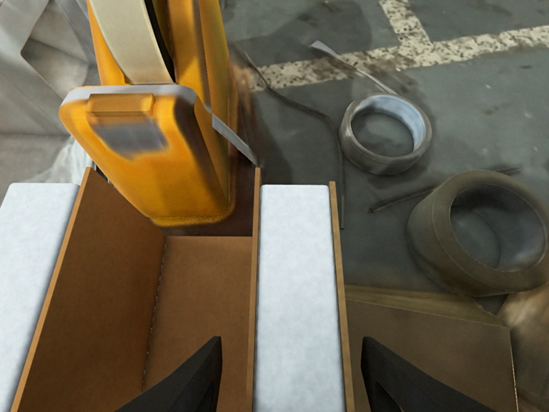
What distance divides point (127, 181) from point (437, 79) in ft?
1.212

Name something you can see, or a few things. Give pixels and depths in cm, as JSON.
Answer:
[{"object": "clear tape roll", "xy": [401, 106], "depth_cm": 30.8}, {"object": "long narrow strip", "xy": [343, 219], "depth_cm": 27.3}, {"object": "brown cardboard", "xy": [341, 293], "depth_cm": 9.4}, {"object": "brownish tape roll", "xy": [453, 273], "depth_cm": 22.2}]

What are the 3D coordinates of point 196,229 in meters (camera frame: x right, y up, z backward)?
(-0.058, -0.017, -0.208)

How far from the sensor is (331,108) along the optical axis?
33.0cm

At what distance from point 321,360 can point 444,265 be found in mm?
184

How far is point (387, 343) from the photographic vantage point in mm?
200

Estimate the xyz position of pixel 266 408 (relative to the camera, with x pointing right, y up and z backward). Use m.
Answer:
(-0.002, -0.059, -0.082)

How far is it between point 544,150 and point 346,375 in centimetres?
37.1

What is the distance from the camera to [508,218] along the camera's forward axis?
0.254 metres

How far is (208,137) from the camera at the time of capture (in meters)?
0.160

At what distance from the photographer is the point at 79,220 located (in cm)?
10.6

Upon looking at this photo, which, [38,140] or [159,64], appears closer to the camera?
[159,64]

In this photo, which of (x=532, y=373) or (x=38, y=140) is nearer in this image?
(x=532, y=373)

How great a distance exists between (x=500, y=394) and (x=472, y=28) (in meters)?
0.432

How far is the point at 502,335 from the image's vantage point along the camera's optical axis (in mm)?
202

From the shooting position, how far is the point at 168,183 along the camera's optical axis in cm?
16.8

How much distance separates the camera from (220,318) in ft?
0.592

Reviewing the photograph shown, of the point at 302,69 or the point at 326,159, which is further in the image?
the point at 302,69
